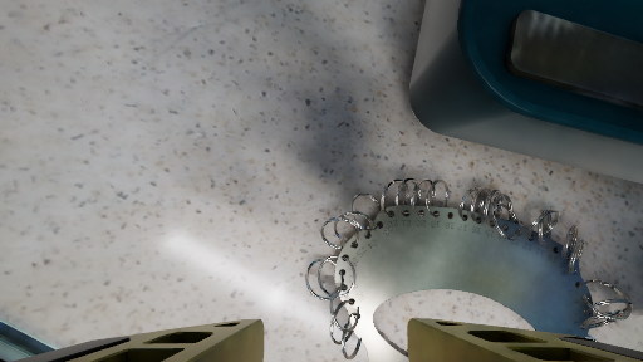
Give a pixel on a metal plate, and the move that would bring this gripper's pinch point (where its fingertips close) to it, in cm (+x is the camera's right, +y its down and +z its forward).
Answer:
[529,292], offset (12.8, 1.8, 6.9)

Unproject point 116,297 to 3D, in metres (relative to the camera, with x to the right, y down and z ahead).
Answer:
(-0.117, 0.066, 0.128)

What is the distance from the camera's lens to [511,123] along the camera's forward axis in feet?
0.33

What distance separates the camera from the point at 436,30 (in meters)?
0.11

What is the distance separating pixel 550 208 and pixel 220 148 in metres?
0.22

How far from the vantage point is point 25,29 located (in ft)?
0.43

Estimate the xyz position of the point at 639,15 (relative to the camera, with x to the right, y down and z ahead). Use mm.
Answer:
(229, -119, 161)

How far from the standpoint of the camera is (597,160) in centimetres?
12.3

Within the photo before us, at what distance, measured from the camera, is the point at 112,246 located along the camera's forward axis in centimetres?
12.9

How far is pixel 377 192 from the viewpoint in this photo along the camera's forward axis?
0.14m

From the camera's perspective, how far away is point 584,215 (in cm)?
15.3

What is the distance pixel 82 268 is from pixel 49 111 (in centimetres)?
9.3

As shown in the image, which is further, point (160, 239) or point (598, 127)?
point (160, 239)

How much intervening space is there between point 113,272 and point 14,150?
8.9 cm

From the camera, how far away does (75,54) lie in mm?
133

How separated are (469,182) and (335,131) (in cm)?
9.4

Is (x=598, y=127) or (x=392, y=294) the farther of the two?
(x=392, y=294)

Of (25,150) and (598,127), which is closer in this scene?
(598,127)
